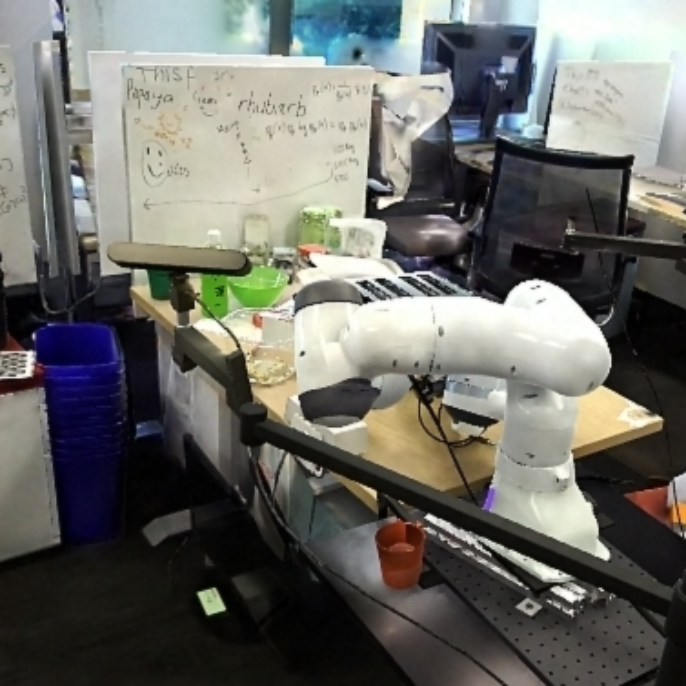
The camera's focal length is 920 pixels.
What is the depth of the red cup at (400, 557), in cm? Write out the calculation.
Actual span: about 10.2 cm
Edge pixels: (400, 522), (400, 589)
Apparent span = 589 - 522 = 67 px
Distance from the camera = focal length * actual span / apparent span = 920 * 10.2 / 67 = 140.1 cm
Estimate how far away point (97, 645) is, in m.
2.271
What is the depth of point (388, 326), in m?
1.239
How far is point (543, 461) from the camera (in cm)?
138.6
